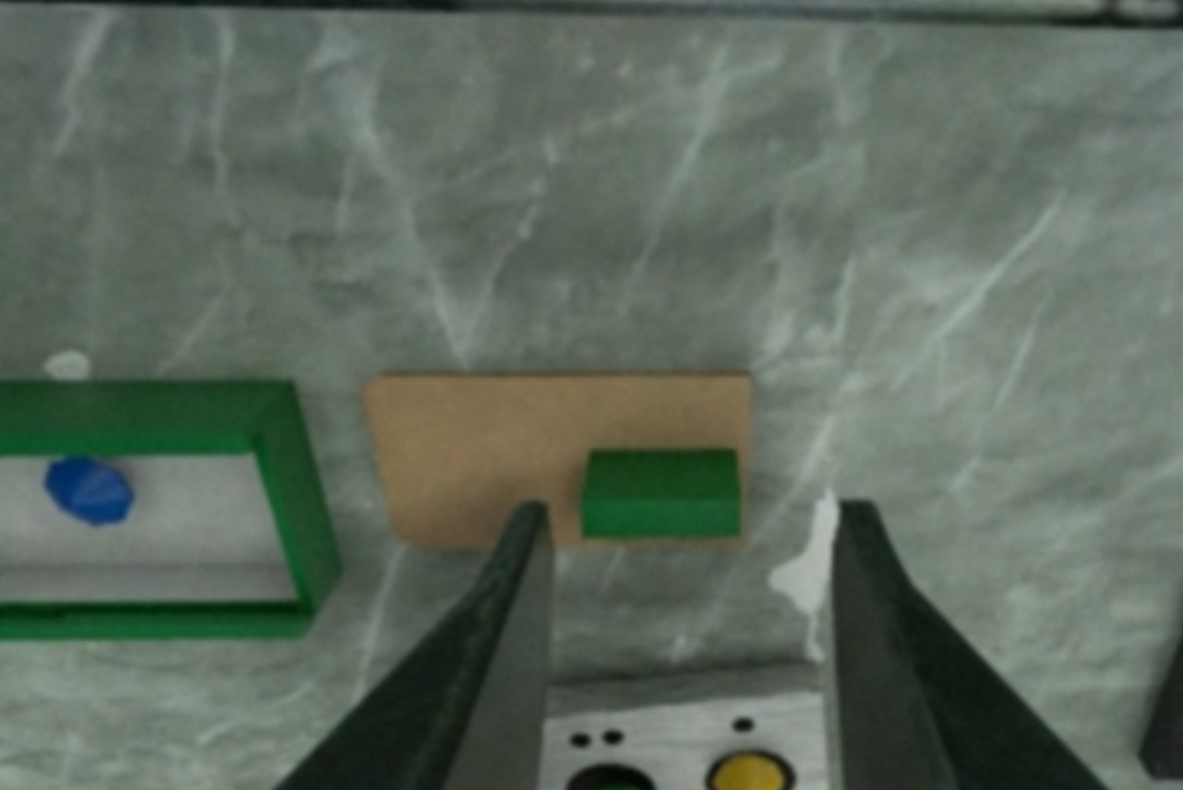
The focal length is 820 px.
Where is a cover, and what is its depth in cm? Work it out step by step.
Pixel: (687, 424)
Edges: (377, 460), (749, 460)
Apparent size = 749 − 377 = 372 px
Real size ≈ 8.6 cm
Distance = focal length × real size ÷ apparent size = 820 × 8.6 ÷ 372 = 19.0 cm
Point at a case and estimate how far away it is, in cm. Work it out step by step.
Pixel: (199, 489)
Edges: (60, 380), (62, 639)
Apparent size = √((62 − 60)² + (639 − 380)²) = 259 px
Real size ≈ 5.9 cm
Distance = focal length × real size ÷ apparent size = 820 × 5.9 ÷ 259 = 18.7 cm
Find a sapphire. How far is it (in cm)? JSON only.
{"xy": [82, 489], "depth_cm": 18.1}
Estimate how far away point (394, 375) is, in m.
0.179
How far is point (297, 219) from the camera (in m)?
0.165
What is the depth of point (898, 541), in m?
0.206
